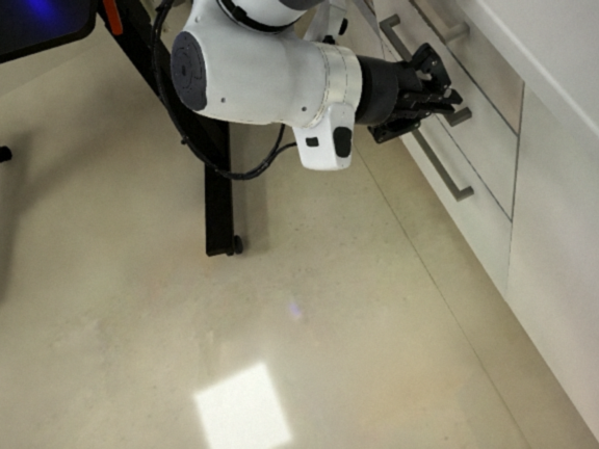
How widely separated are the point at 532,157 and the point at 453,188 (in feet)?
1.093

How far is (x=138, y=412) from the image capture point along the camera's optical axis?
1408 millimetres

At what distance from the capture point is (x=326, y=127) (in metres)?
0.603

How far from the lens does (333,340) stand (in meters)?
1.360

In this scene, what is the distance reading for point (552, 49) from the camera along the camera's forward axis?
0.525 meters

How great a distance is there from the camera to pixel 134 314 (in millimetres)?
1534

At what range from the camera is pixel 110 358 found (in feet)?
4.905

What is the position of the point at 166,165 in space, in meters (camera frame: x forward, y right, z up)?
(1.735, -0.387, 0.171)

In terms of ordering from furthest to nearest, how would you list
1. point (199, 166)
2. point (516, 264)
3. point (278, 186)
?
point (199, 166)
point (278, 186)
point (516, 264)

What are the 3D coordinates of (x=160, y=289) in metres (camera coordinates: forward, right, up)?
(1.547, -0.361, -0.169)

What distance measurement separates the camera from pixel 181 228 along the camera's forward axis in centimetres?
161.9

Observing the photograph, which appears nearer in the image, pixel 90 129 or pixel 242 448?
pixel 242 448

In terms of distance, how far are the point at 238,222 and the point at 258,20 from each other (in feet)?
3.429

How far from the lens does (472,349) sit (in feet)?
4.164

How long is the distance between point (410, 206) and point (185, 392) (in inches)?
27.42

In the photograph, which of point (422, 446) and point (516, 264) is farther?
point (422, 446)

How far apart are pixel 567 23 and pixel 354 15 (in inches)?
31.27
